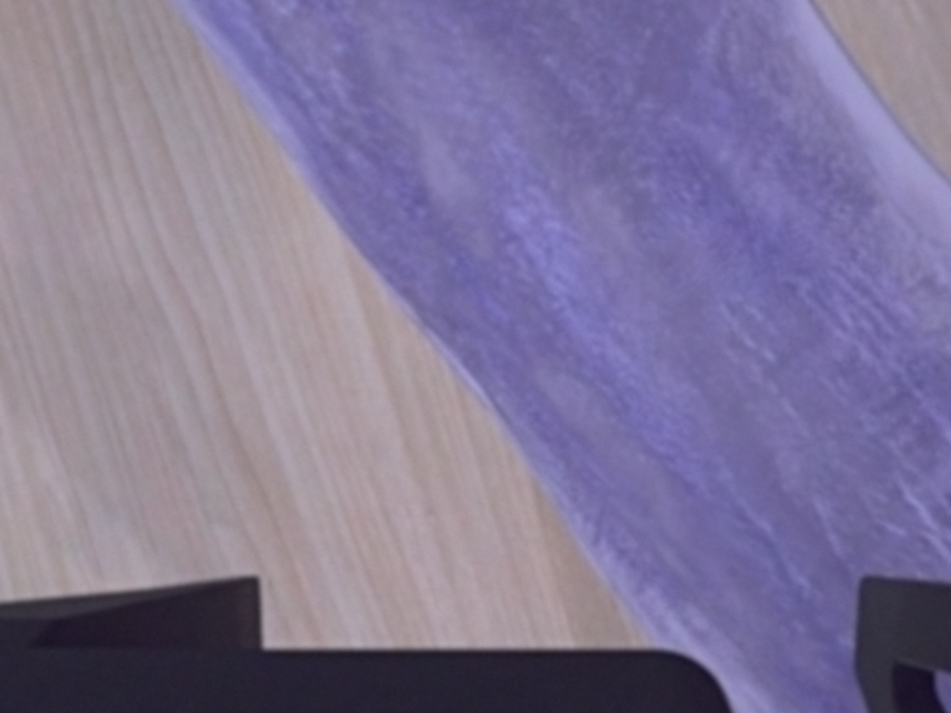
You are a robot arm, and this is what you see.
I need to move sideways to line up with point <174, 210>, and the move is 90 mm to the left.
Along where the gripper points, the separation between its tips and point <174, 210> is 165 mm.
